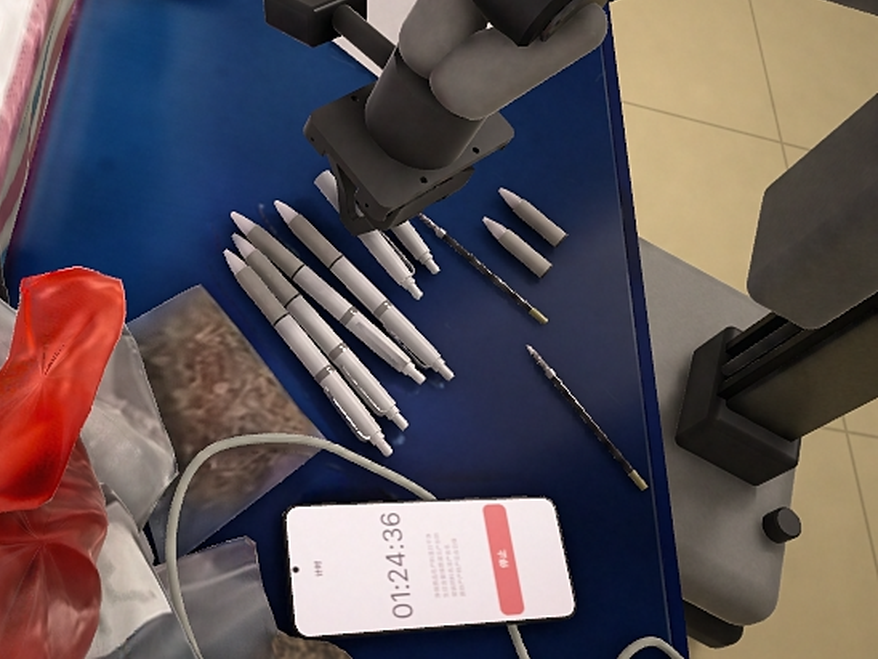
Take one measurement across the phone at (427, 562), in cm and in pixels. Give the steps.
Physical size ~ 6.7 cm
Opposite edges: (423, 500), (433, 631)
Size in pixels = sqrt((433 - 423)**2 + (631 - 500)**2) = 131 px
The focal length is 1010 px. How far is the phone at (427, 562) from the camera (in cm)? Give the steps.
Depth = focal length * physical size / size in pixels = 1010 * 6.7 / 131 = 51.7 cm
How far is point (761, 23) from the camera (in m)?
2.136
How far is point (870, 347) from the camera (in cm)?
107.1
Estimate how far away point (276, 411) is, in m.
0.544
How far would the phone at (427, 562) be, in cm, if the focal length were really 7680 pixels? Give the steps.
Depth = focal length * physical size / size in pixels = 7680 * 6.7 / 131 = 392.8 cm
